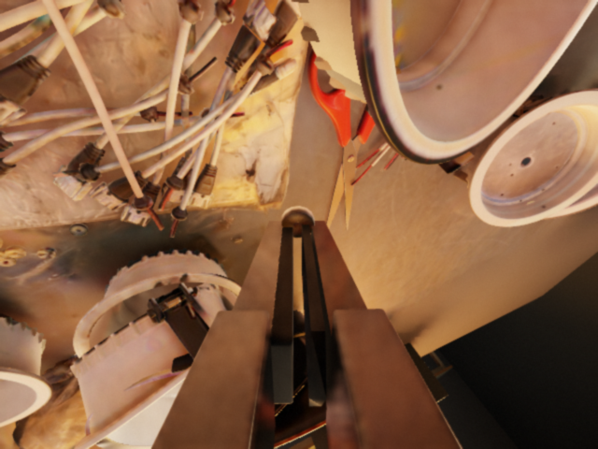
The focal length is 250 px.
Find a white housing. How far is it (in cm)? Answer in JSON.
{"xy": [153, 340], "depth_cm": 14.1}
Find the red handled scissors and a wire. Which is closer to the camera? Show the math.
Red handled scissors: at (342, 122), depth: about 19.2 cm
Wire: at (234, 63), depth: about 12.9 cm
Comparison: 12.9 < 19.2
Closer: wire
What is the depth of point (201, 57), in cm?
13.4
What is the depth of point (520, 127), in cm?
22.9
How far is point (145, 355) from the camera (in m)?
0.137
